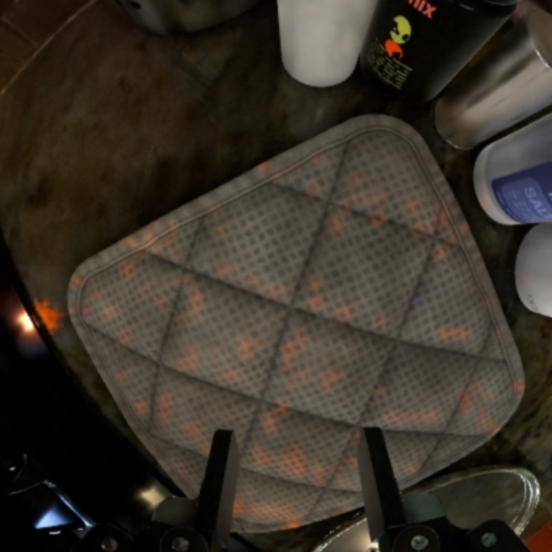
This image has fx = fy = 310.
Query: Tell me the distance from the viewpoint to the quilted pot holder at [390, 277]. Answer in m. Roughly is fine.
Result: about 0.13 m
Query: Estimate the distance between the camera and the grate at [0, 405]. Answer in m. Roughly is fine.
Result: about 0.14 m
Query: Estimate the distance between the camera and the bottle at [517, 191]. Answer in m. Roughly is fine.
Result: about 0.10 m
